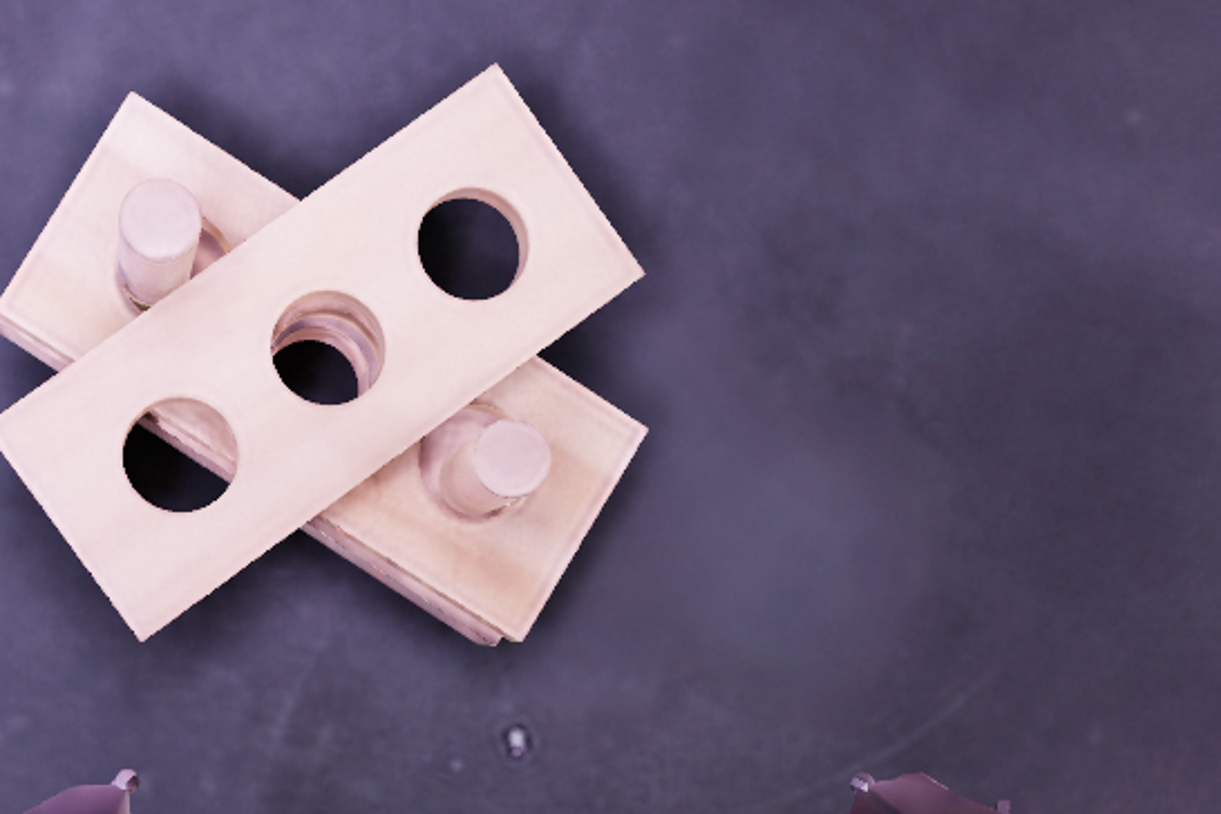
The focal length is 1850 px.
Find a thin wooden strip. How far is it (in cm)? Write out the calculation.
Position in the image: (349, 251)
Opposite edges: (62, 534), (572, 170)
Span in the image = sqrt((572 - 62)**2 + (534 - 170)**2) = 627 px
Actual span ~ 6.9 cm
Depth = focal length * actual span / span in the image = 1850 * 6.9 / 627 = 20.4 cm
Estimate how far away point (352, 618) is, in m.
0.222
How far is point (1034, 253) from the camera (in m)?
0.234
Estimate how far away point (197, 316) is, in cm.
19.9
